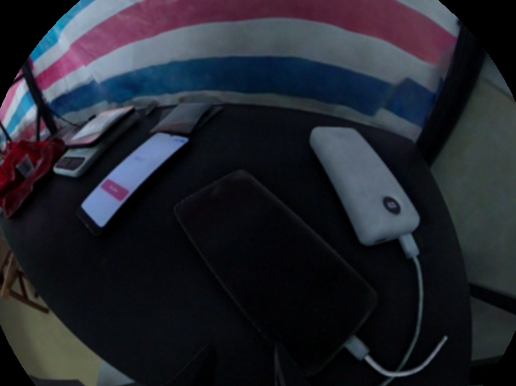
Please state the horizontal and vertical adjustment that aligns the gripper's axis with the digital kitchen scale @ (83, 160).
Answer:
Left: 271 mm, up: 125 mm.
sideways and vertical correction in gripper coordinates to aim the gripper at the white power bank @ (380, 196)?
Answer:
Right: 110 mm, up: 70 mm.
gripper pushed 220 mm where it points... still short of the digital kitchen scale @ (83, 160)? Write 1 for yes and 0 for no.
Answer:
0
